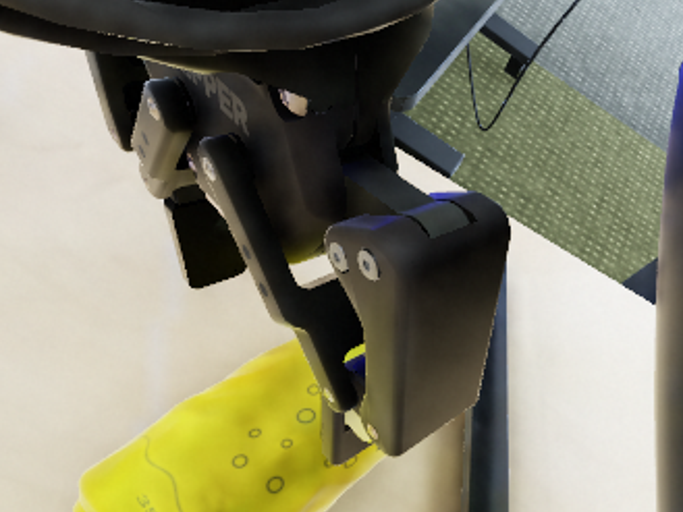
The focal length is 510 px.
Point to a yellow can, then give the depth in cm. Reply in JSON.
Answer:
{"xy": [200, 481], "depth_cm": 19.0}

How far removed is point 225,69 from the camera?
3.74 inches

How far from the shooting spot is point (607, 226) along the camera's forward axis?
1.259m

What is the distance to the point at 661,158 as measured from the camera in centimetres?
140.4

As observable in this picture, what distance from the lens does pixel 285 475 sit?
19.5 cm

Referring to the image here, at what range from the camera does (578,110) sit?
1442 millimetres

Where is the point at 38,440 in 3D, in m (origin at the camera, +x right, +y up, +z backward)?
(-0.114, -0.082, -0.254)

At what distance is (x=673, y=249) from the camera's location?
5.43 inches

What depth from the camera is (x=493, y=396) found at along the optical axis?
0.258 meters

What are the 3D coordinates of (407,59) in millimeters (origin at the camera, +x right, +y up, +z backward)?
(16, 36, -105)

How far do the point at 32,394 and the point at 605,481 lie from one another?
0.927 ft

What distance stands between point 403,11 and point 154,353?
0.745 feet

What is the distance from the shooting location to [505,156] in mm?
1326
